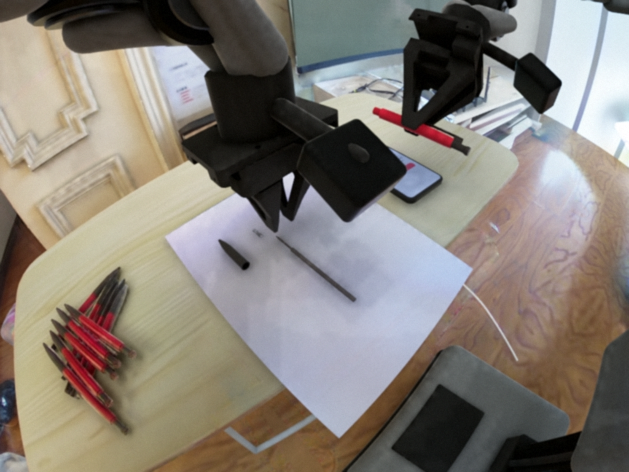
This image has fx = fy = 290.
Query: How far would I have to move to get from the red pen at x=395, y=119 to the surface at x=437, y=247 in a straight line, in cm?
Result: Straight line: 13.4 centimetres.
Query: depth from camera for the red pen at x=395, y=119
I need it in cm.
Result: 24.0 centimetres from the camera.
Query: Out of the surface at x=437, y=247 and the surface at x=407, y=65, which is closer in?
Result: The surface at x=407, y=65 is closer.
